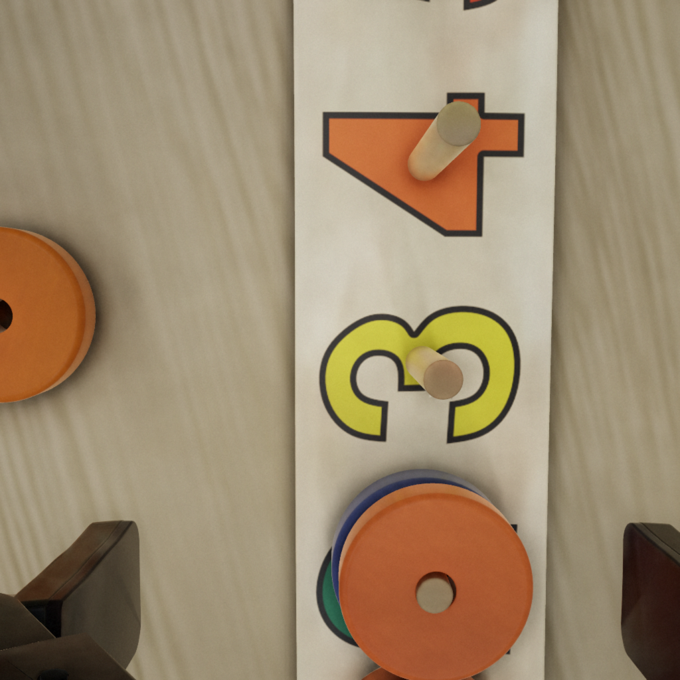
Please state the horizontal and vertical adjustment that aligns the gripper's axis with the spot at (391, 404). I need it in mm.
Answer:
4 mm to the right and 24 mm up in the gripper's own frame.
Please report the distance between the fingertips and the spot at (529, 600). I need it in mm.
Answer:
31 mm.
How far do the arm's fingertips sit from the spot at (36, 0) (mm)?
Answer:
approx 137 mm
